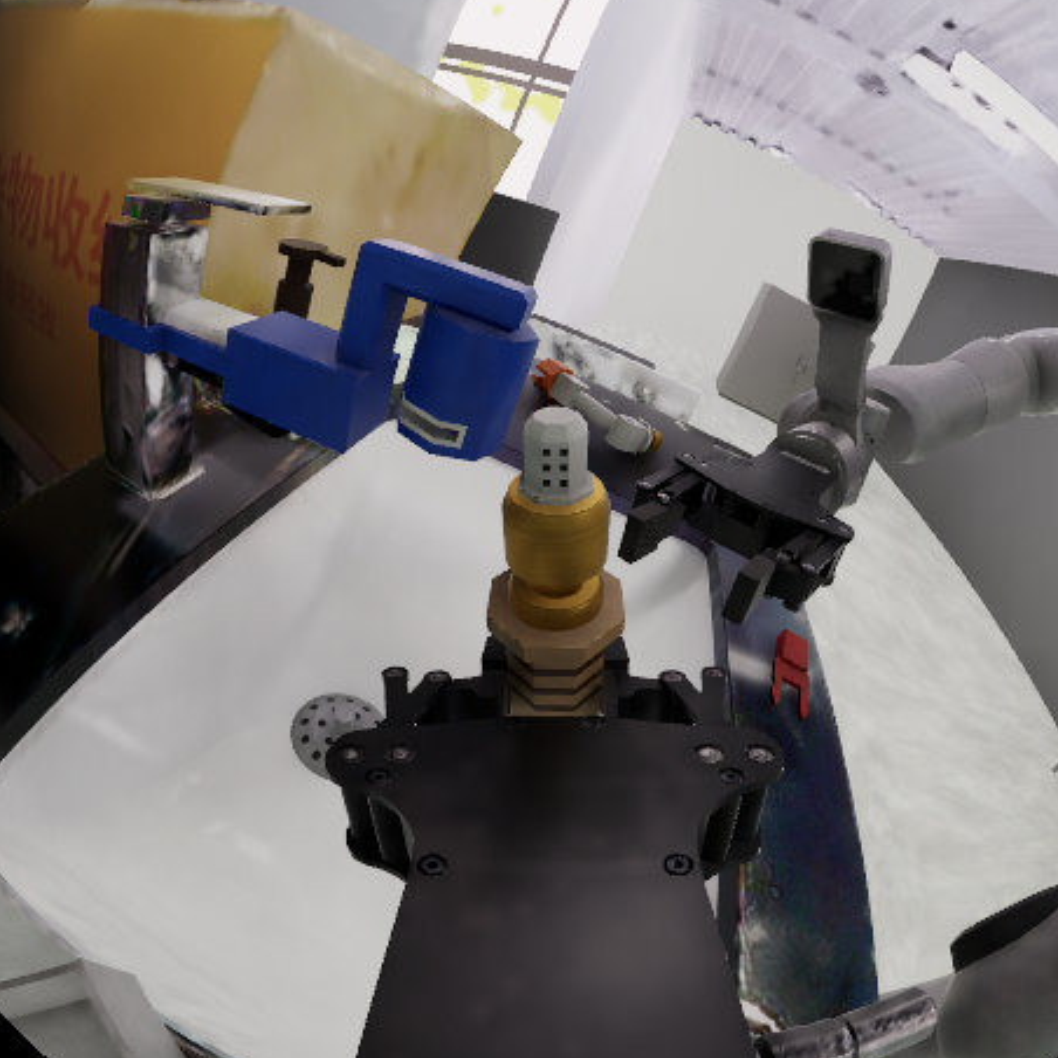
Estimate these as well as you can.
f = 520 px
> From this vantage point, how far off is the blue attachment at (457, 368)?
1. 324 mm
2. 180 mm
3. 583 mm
2. 180 mm
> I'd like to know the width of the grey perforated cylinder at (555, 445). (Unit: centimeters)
1.3 cm
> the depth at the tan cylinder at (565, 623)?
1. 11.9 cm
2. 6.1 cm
1. 11.9 cm
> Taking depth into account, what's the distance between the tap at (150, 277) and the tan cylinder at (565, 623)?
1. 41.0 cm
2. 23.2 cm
2. 23.2 cm
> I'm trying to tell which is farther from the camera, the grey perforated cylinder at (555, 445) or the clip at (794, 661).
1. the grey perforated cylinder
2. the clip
2. the clip
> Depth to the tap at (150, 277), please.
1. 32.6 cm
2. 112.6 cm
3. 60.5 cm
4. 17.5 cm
4. 17.5 cm
